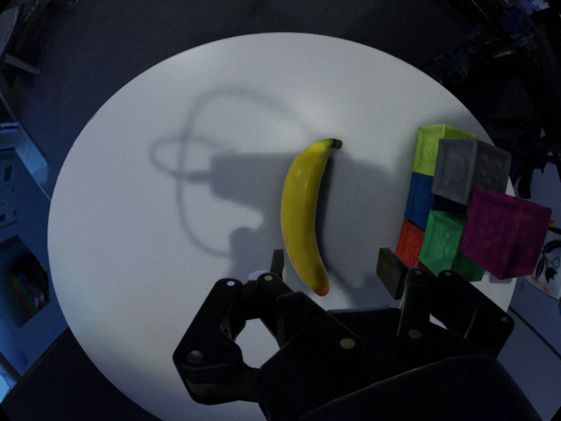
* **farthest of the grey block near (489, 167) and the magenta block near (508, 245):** the grey block
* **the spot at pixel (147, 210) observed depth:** 10 inches
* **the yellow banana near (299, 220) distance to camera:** 9 inches
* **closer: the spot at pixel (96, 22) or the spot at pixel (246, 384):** the spot at pixel (246, 384)
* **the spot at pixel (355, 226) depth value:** 10 inches
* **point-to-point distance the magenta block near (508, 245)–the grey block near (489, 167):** 3 inches
